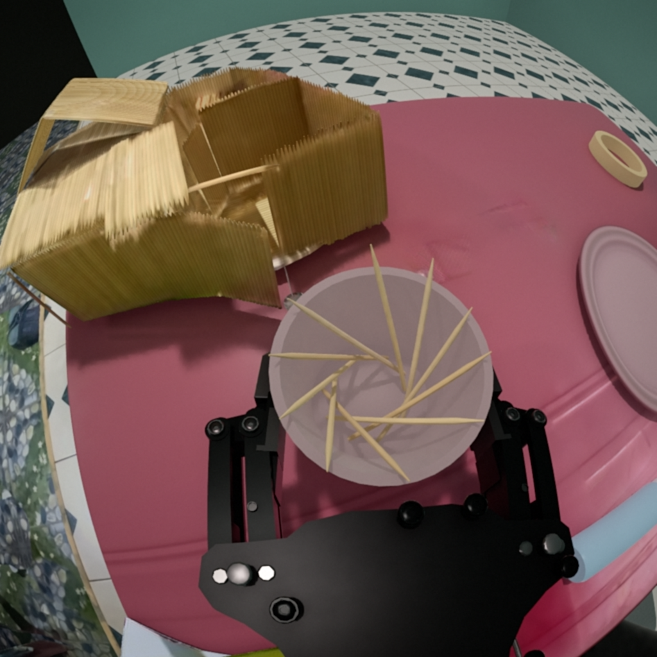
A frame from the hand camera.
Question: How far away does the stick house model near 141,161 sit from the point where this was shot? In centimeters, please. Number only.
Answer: 12.0

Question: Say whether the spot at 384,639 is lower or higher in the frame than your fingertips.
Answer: lower

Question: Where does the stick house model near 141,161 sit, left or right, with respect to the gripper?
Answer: left

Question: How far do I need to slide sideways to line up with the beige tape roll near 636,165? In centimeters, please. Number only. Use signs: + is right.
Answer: 33.7

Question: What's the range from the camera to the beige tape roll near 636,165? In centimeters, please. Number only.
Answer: 22.7

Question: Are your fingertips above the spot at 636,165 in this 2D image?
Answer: no

